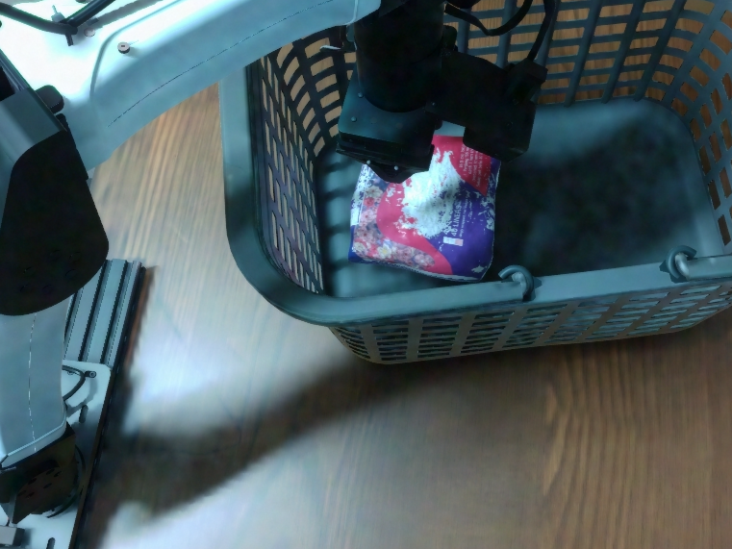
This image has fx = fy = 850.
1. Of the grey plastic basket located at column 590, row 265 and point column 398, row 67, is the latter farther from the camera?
no
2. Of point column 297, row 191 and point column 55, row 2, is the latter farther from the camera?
no
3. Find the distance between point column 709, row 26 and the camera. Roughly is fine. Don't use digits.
seventy-one centimetres
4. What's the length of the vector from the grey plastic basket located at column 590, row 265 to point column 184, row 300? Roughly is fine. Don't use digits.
thirty-eight centimetres
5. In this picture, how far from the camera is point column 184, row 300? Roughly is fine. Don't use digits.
eighty centimetres
